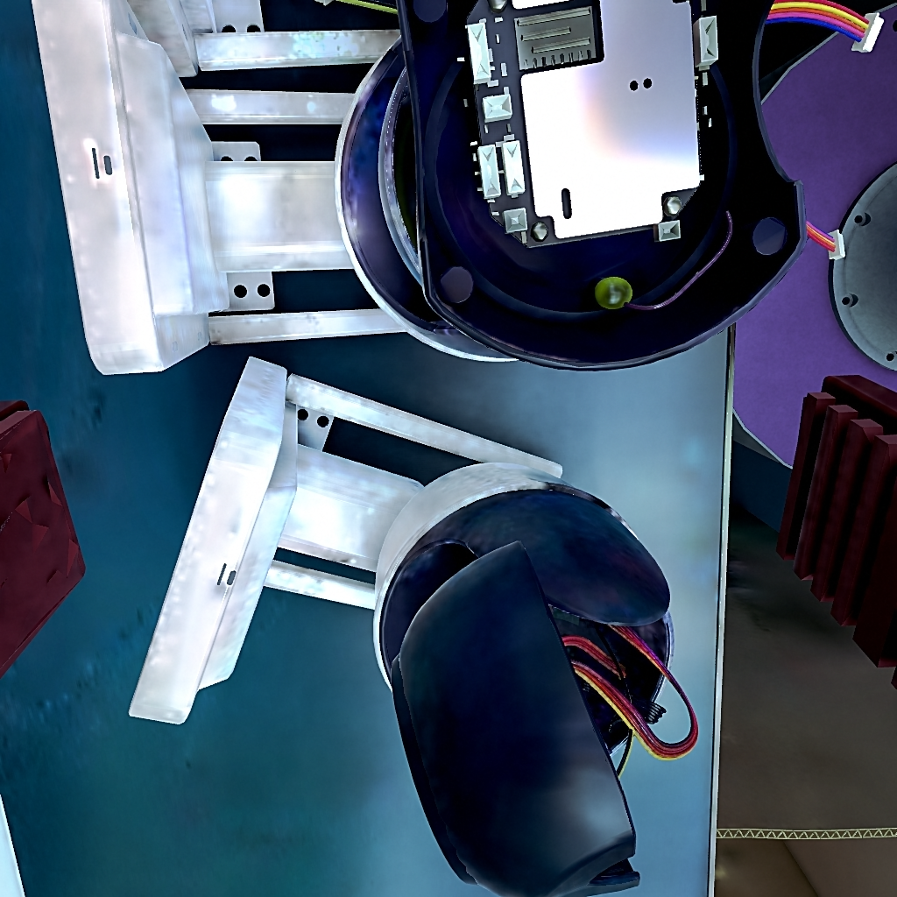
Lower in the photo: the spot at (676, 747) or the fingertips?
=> the spot at (676, 747)
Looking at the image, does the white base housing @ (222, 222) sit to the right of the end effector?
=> no
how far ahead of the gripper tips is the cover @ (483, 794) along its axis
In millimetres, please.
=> 39 mm
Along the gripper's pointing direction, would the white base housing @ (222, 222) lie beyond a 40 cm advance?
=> no
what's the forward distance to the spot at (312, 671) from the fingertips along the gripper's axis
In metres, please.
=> 0.239 m
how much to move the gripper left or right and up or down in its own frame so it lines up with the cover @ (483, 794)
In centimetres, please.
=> 1.1 cm to the right, then 9.8 cm down
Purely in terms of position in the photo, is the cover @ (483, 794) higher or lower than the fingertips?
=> lower
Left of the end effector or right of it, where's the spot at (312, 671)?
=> left
